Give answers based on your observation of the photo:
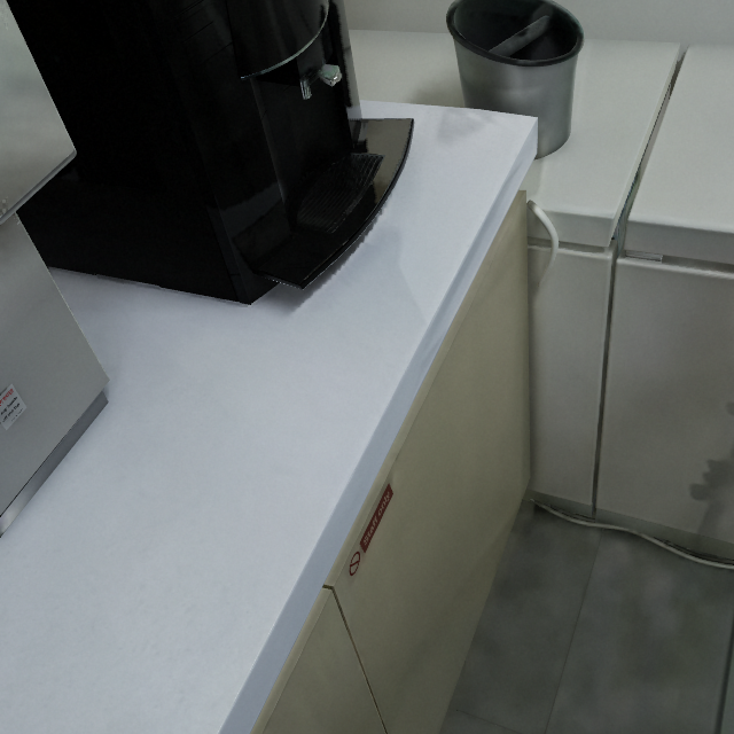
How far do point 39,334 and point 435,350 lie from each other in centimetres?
34.5

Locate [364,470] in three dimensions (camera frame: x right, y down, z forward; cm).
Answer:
(-0.2, 8.4, 66.0)

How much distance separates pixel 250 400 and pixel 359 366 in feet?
0.325

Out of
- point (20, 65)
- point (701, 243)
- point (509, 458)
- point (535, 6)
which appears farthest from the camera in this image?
point (509, 458)

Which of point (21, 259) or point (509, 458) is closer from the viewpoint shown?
point (21, 259)

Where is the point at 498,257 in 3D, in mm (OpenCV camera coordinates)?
(153, -128, 957)

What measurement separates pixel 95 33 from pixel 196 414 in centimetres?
31.1

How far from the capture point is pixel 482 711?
1.334 metres

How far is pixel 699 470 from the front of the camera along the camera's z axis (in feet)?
4.154

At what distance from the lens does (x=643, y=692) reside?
1.317 m

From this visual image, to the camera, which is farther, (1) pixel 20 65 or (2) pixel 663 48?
(2) pixel 663 48

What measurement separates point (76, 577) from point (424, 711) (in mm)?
617

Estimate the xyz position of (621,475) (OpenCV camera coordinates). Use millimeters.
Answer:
(419, 179, 1352)

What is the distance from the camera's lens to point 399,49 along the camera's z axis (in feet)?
4.563

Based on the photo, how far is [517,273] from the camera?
1061mm

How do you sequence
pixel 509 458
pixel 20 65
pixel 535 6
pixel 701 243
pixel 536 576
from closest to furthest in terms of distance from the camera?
pixel 20 65
pixel 701 243
pixel 535 6
pixel 509 458
pixel 536 576

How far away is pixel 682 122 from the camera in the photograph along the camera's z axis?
111.7 centimetres

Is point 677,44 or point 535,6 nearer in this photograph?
point 535,6

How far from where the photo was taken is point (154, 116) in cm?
65.6

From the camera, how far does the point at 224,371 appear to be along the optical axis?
73.8cm

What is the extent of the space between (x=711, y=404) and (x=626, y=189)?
33.3cm

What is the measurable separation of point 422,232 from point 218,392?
270 millimetres

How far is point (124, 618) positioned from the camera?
0.581 meters
